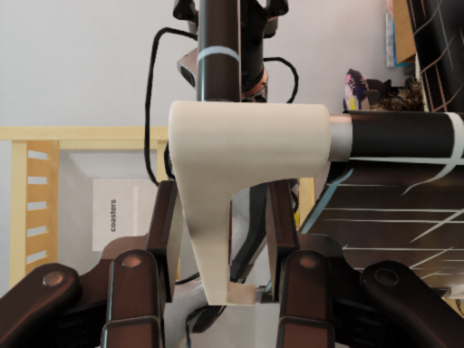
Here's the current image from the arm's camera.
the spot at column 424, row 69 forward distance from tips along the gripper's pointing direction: 24.7 centimetres
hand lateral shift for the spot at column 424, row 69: right: 17.3 centimetres
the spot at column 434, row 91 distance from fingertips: 28.7 centimetres
